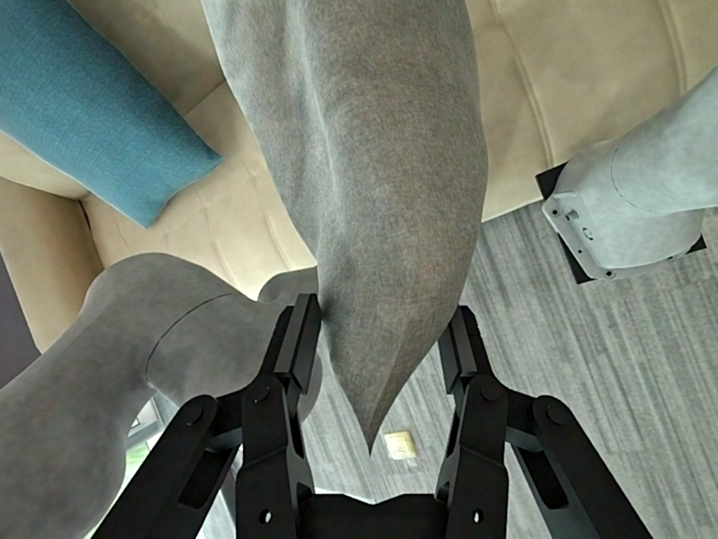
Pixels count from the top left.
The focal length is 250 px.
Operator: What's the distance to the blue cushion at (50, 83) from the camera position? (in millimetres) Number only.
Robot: 538
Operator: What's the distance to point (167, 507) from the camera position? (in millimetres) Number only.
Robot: 68
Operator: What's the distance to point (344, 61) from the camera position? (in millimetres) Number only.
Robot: 107
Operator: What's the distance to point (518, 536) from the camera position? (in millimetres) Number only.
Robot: 889
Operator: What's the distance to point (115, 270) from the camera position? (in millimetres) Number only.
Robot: 269
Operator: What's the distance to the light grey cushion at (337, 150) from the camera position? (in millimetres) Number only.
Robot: 109
